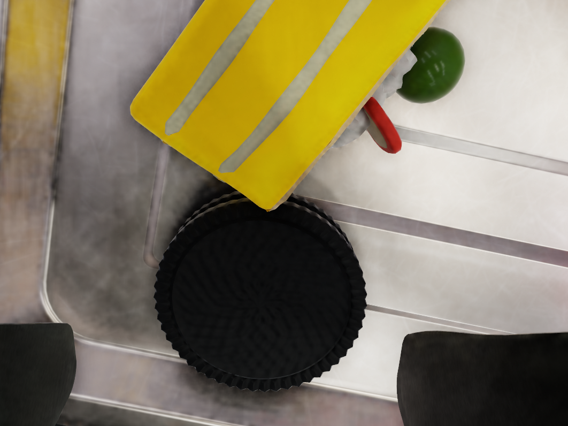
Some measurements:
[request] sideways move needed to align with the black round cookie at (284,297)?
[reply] 0.7 centimeters to the right.
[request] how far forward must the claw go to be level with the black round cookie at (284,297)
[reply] 1.6 centimeters.
